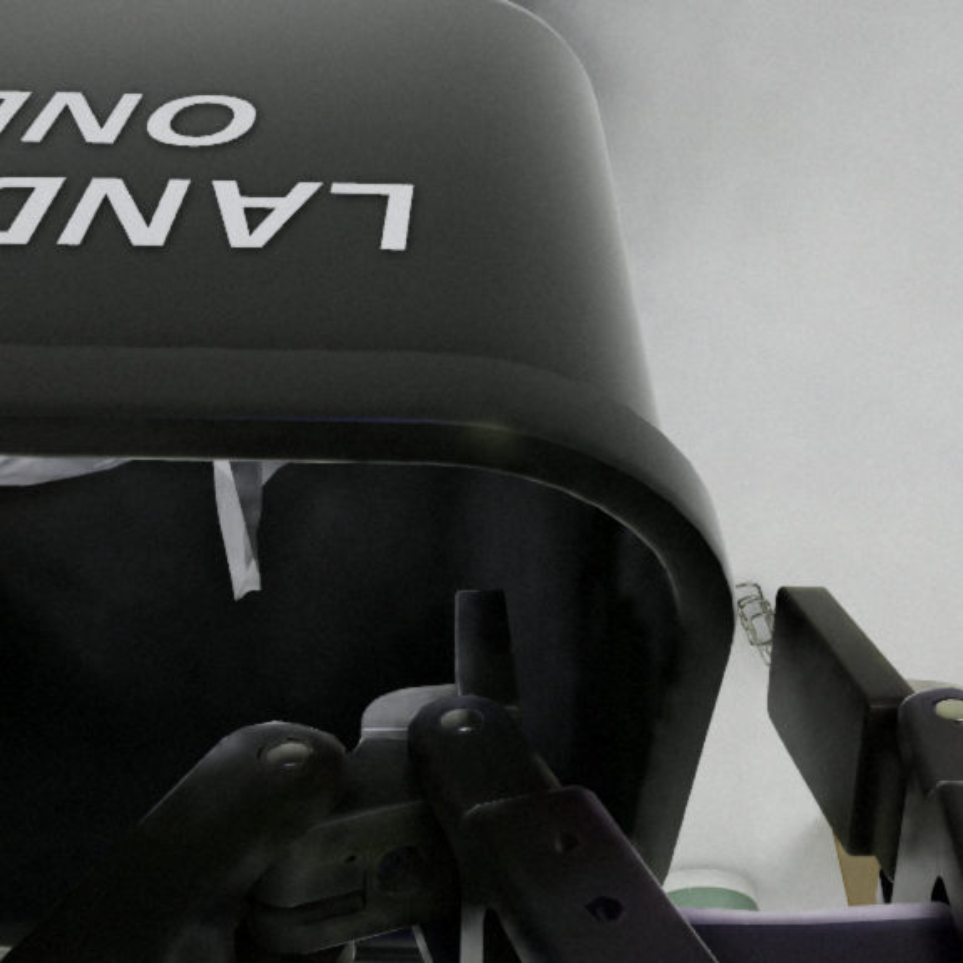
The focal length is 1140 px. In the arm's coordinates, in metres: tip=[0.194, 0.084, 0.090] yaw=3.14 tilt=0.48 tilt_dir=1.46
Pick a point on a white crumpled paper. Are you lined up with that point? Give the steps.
White crumpled paper: at (236, 529)
Going straight down, the gripper lands at: (614, 410)
Offset right in the picture ≈ -0.075 m
Offset up in the picture ≈ -0.033 m
Picture right, in the arm's axes = (cos(yaw), sin(yaw)) = (cos(3.14), sin(3.14)) = (-1.000, 0.002)
Picture up, in the arm's axes = (-sin(yaw), cos(yaw)) = (-0.002, -1.000)
Move = offset right × picture right + offset up × picture up = -0.075 × (-1.000, 0.002) + (-0.033) × (-0.002, -1.000) = (0.075, 0.033) m
Target = tip + move = (0.194, 0.084) + (0.075, 0.033) = (0.269, 0.117) m
Length of the move = √(0.075² + 0.033²) = 0.082 m
Lined up (within 0.02 m)? 0.082 ≥ 0.02, so no
